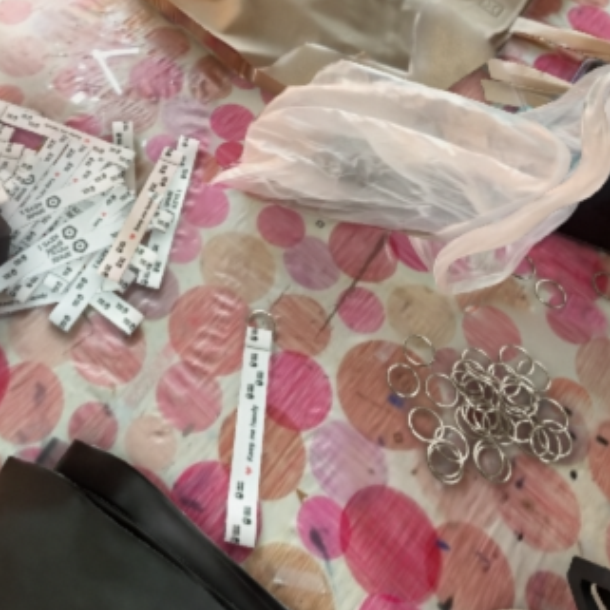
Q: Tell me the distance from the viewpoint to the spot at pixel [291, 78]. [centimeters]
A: 49.4 centimeters.
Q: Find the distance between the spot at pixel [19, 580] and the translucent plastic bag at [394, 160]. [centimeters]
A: 38.1 centimeters.
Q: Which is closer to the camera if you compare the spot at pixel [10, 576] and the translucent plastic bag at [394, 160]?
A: The spot at pixel [10, 576].
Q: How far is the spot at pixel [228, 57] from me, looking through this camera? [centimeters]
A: 49.3 centimeters.
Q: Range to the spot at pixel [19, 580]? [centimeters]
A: 31.6 centimeters.
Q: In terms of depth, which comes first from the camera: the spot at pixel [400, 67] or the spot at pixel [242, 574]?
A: The spot at pixel [242, 574].
